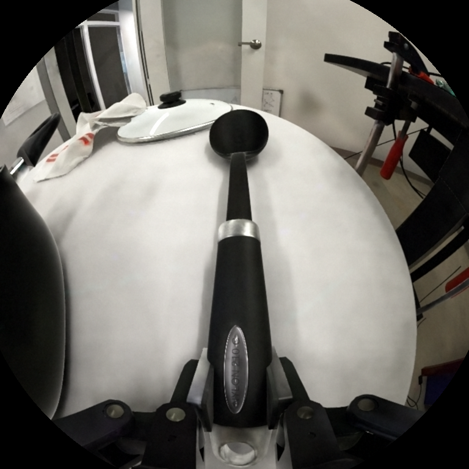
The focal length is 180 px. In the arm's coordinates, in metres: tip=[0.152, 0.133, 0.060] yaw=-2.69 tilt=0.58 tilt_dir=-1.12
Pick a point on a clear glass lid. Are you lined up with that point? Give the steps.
Clear glass lid: at (157, 127)
Where the gripper would land: (238, 358)
Gap right in the image: about -0.127 m
Gap up in the image: about 0.283 m
Image right, in the arm's axes = (cos(yaw), sin(yaw)) = (cos(-2.69), sin(-2.69)) = (-0.900, -0.436)
Image up, in the arm's axes = (-sin(yaw), cos(yaw)) = (0.436, -0.900)
Move = gap right * image right + gap up * image up = -0.127 * (-0.900, -0.436) + 0.283 * (0.436, -0.900) = (0.238, -0.199) m
Target = tip + move = (0.152, 0.133) + (0.238, -0.199) = (0.390, -0.066) m
Length of the move = sqrt(0.238^2 + (-0.199)^2) = 0.310 m
Lined up (within 0.02 m)? 0.310 >= 0.02, so no
